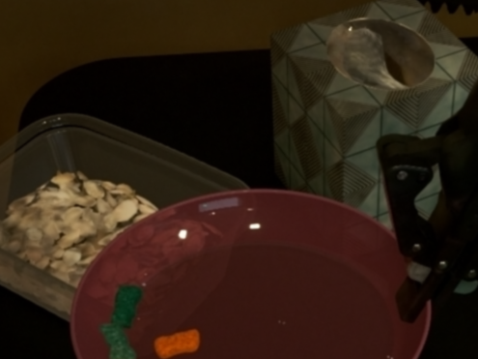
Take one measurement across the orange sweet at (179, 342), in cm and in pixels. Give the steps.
True span ~ 2.3 cm
Endpoints: (155, 349), (199, 338)
Span in pixels = sqrt((199 - 155)**2 + (349 - 338)**2) = 45 px
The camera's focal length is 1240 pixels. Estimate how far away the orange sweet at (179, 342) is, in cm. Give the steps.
Depth = focal length * true span / span in pixels = 1240 * 2.3 / 45 = 63.4 cm
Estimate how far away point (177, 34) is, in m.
1.065
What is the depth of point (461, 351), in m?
0.804
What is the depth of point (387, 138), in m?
0.600
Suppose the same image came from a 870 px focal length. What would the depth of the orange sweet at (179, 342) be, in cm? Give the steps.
Depth = focal length * true span / span in pixels = 870 * 2.3 / 45 = 44.5 cm
